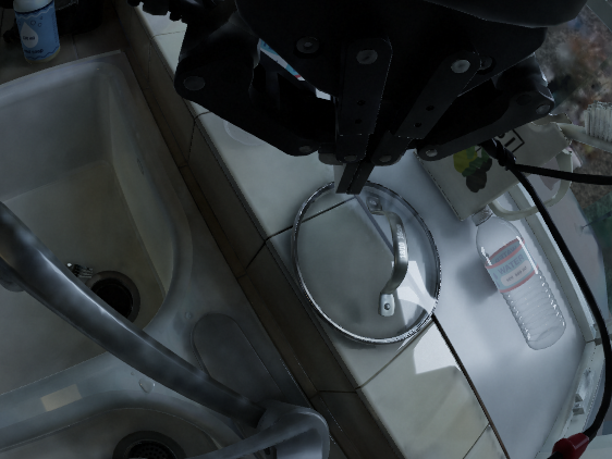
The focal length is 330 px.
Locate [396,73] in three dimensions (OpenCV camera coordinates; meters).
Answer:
(0.026, -0.042, 0.081)

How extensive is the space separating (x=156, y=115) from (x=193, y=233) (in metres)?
0.183

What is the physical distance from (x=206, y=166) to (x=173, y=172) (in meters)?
0.064

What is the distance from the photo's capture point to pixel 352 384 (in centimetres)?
26.4

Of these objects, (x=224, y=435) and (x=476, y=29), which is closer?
(x=476, y=29)

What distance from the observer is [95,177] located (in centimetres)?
56.4

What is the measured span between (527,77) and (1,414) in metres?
0.451

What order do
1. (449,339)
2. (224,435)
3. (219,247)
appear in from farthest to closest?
(219,247)
(449,339)
(224,435)

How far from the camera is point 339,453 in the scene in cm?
30.6

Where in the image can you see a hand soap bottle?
[45,28]

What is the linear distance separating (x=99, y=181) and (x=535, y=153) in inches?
28.32

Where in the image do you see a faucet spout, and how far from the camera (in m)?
(130,343), 0.162 m

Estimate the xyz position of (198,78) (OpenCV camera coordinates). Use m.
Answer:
(-0.027, -0.039, 0.074)

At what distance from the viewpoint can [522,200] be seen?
46.3cm

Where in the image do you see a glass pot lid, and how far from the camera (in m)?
(370, 280), 0.283 m

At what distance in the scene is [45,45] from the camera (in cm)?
32.5

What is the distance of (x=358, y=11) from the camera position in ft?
0.200

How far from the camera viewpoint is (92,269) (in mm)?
498

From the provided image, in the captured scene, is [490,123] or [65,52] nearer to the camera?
[490,123]

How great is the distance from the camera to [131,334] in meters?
0.163
